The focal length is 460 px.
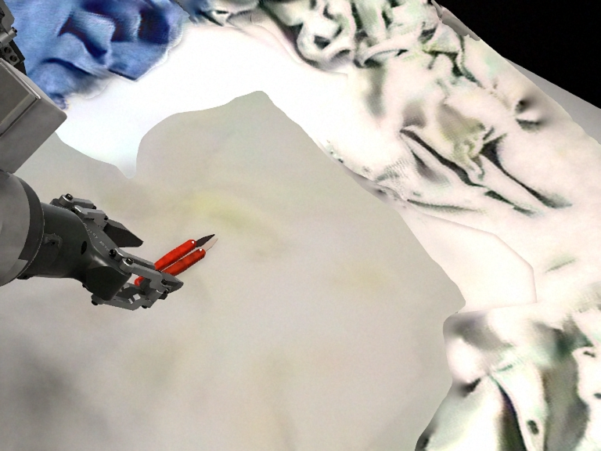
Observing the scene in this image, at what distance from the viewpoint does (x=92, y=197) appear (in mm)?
570

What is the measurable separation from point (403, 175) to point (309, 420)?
453 millimetres

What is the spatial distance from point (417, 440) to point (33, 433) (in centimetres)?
34.8

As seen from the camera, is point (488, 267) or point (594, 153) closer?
point (488, 267)

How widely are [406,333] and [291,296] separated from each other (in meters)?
0.15

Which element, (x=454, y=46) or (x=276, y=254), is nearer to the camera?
(x=276, y=254)

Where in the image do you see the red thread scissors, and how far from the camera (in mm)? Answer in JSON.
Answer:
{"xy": [176, 254], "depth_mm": 510}

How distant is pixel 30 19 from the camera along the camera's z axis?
720 millimetres

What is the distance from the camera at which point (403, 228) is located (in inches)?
27.77

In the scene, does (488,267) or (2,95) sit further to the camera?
(488,267)

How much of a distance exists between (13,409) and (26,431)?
2.4 centimetres

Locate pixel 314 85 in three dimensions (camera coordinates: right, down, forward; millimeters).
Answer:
(29, -282, 927)

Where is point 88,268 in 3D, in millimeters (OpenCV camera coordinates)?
(-148, 30, 320)

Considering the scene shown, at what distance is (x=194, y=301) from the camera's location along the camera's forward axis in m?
0.49

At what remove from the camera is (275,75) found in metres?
0.91

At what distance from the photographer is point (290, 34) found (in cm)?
100.1

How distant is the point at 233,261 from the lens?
21.08 inches

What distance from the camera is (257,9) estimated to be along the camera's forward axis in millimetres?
1034
